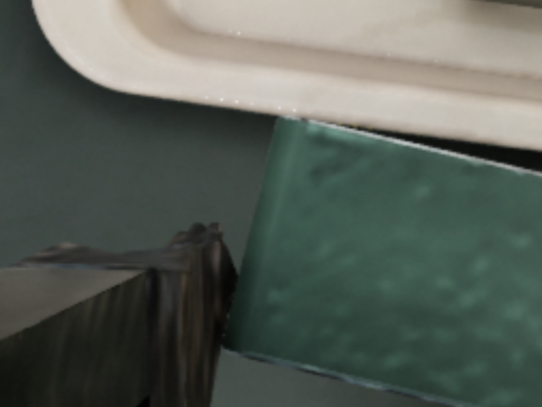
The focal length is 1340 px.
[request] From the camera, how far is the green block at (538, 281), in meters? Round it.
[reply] Somewhere near 0.11 meters.
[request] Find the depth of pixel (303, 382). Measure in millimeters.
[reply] Estimated at 213 millimeters.
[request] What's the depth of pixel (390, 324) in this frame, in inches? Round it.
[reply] 5 inches, roughly.
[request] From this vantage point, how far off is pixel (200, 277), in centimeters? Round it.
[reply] About 11 centimeters.
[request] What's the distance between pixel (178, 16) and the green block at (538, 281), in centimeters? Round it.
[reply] approx 11 centimeters
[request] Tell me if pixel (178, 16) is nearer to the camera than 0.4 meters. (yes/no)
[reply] Yes.
